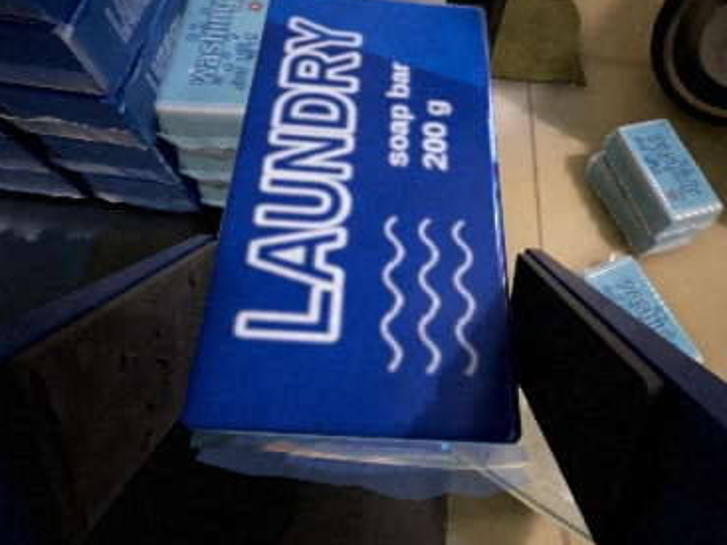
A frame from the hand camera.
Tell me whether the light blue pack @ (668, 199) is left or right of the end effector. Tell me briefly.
right
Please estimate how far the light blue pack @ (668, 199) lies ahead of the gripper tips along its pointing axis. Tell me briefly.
22.8 centimeters.
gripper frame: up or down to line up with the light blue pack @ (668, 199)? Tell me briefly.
Move down.
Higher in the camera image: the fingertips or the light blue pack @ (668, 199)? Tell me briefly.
The light blue pack @ (668, 199) is higher in the camera image.
